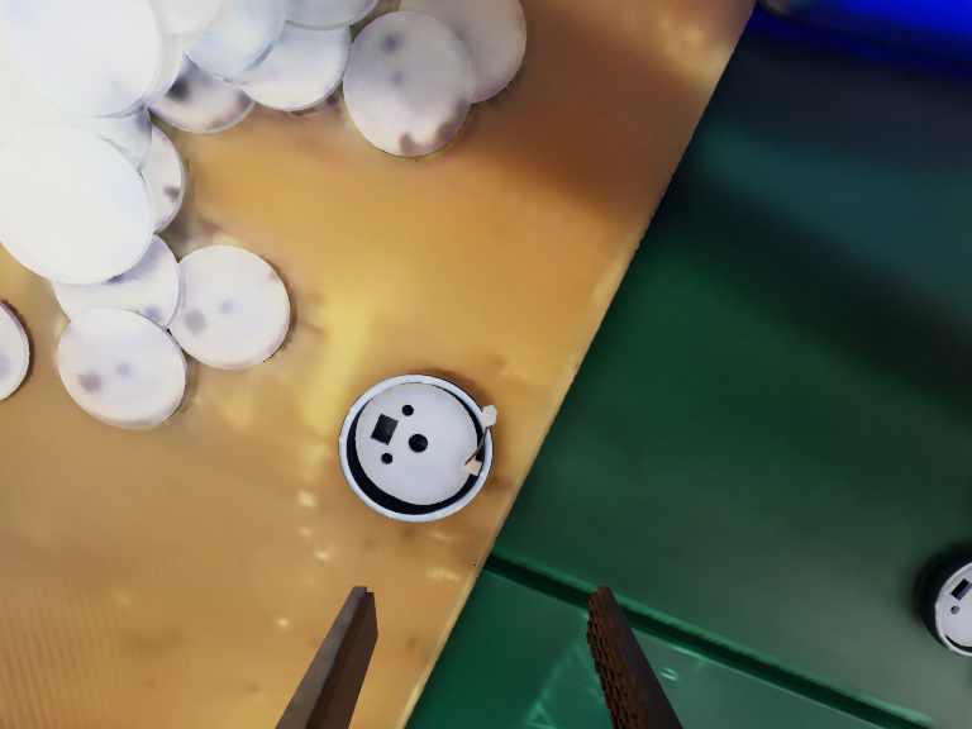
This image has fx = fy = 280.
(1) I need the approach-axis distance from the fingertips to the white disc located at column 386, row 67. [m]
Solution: 0.047
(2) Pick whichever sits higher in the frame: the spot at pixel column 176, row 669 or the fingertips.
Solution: the fingertips
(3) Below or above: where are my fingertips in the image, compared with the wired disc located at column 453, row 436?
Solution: below
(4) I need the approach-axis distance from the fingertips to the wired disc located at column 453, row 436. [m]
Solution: 0.025
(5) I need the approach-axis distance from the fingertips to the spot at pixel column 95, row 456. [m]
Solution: 0.028
